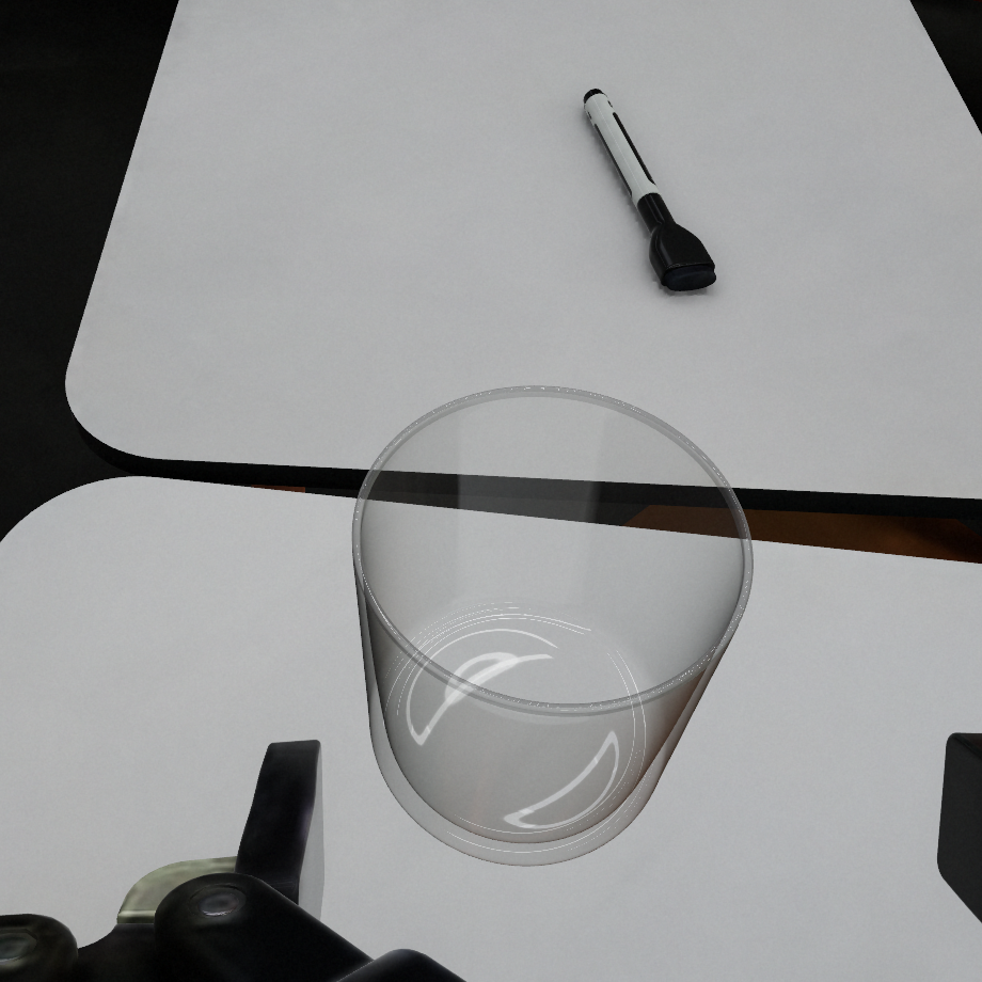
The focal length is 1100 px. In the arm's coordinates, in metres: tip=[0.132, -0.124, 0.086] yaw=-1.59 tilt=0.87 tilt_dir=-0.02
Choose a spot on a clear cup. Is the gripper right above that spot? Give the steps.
Clear cup: pixel (541, 672)
Where the gripper would land: (537, 971)
Error right in the picture ≈ 0.009 m
Error up in the picture ≈ 0.075 m
Picture right, in the arm's axes = (cos(yaw), sin(yaw)) = (cos(-1.59), sin(-1.59)) = (-0.019, -1.000)
Picture up, in the arm's axes = (-sin(yaw), cos(yaw)) = (1.000, -0.019)
Move = error right · picture right + error up · picture up = 0.009 · (-0.019, -1.000) + 0.075 · (1.000, -0.019) = (0.075, -0.010) m
New position = tip + move = (0.132, -0.124) + (0.075, -0.010) = (0.207, -0.134) m
Distance to move = √(0.075² + (-0.010)²) = 0.076 m
Lined up (within 0.02 m)? 0.076 ≥ 0.02, so no
